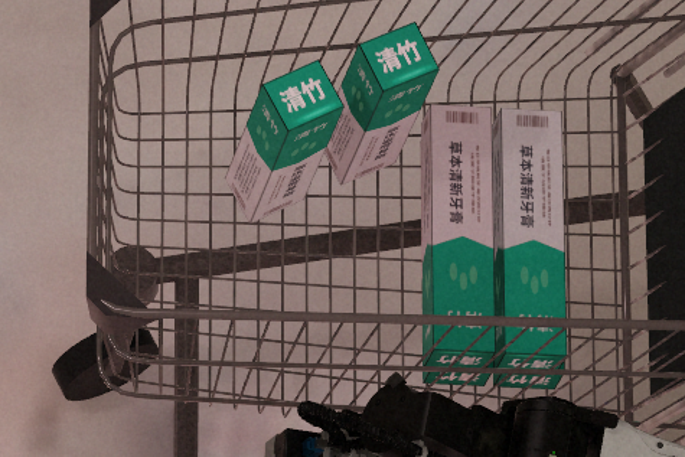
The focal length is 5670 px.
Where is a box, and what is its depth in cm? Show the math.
Position in the image: (472, 278)
Opposite edges: (422, 210), (493, 209)
Apparent size = √((493 − 422)² + (210 − 209)²) = 71 px
Real size ≈ 6.2 cm
Depth = focal length × real size ÷ apparent size = 5670 × 6.2 ÷ 71 = 495.1 cm
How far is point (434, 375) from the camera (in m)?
4.781
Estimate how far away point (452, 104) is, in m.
4.900
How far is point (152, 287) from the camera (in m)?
5.156
